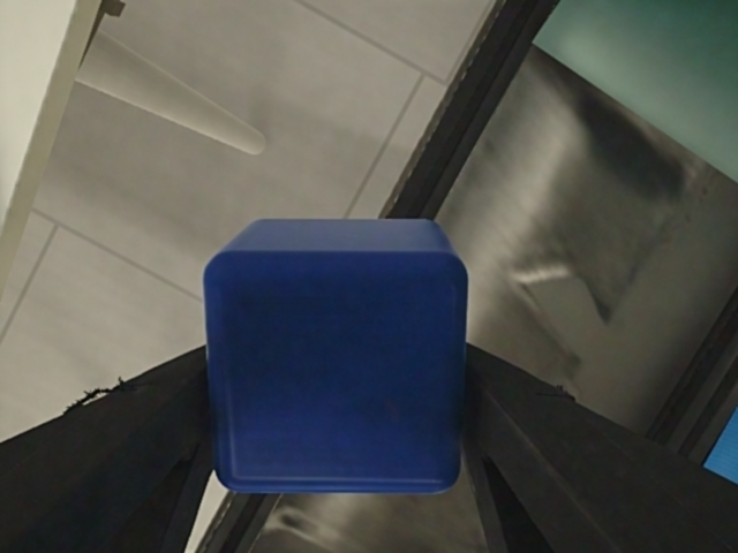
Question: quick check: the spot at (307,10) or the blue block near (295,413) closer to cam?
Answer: the blue block near (295,413)

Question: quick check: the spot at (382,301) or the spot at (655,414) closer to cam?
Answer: the spot at (382,301)

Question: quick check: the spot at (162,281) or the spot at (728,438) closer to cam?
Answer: the spot at (728,438)

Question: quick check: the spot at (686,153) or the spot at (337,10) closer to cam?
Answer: the spot at (686,153)

